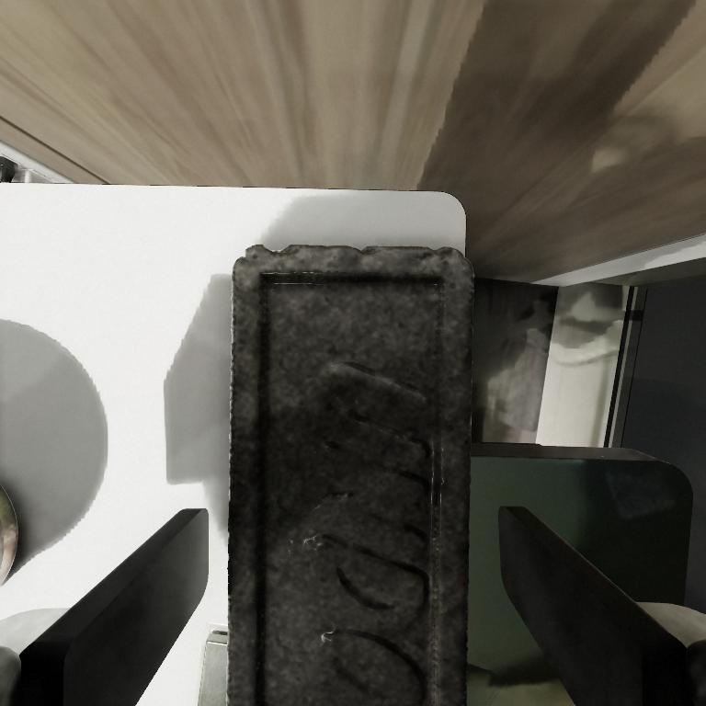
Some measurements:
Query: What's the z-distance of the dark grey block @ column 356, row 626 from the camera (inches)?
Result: ~2.4 in
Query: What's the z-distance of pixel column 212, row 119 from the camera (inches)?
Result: ~11.7 in
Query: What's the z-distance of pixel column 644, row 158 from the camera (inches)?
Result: ~11.5 in
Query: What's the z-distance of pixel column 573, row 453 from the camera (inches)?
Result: ~5.8 in
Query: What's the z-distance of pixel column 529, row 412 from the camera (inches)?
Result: ~35.6 in
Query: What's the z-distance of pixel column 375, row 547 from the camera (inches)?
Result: ~2.4 in
